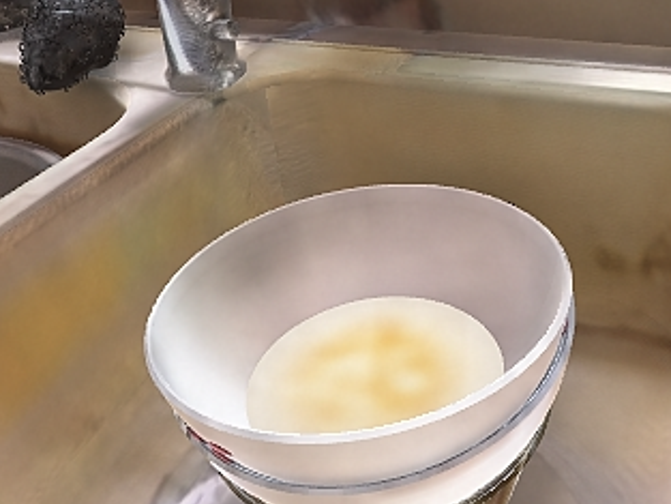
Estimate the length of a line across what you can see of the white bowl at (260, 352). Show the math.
True span ≈ 15.5 cm
Edges: (162, 392), (572, 275)
Span in pixels = √((572 − 162)² + (392 − 275)²) = 426 px
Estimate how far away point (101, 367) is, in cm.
36.6
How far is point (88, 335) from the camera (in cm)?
35.6
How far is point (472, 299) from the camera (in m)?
0.325
